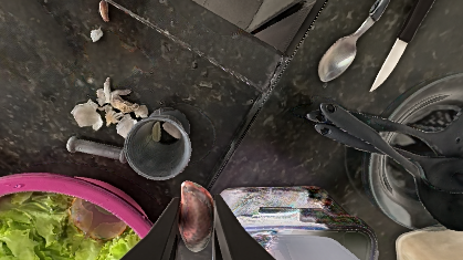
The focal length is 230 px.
Prompt: What advance is still needed to bring the fingertips level with the large pink basin @ (101, 217)?
a) 6.6 centimeters
b) 14.2 centimeters
Response: b) 14.2 centimeters

Prompt: How far apart are the jaw tips and the small knife @ (425, 1)?
a) 16.5 centimeters
b) 11.3 centimeters
c) 35.4 centimeters
d) 24.2 centimeters
Response: c) 35.4 centimeters

Prompt: If the end effector should aim straight at the large pink basin @ (101, 217), what in-plane move is needed?
a) left by 13.0 centimeters, down by 15.7 centimeters
b) left by 13.0 centimeters, up by 15.7 centimeters
c) right by 13.0 centimeters, down by 15.7 centimeters
d) right by 13.0 centimeters, up by 15.7 centimeters
Response: a) left by 13.0 centimeters, down by 15.7 centimeters

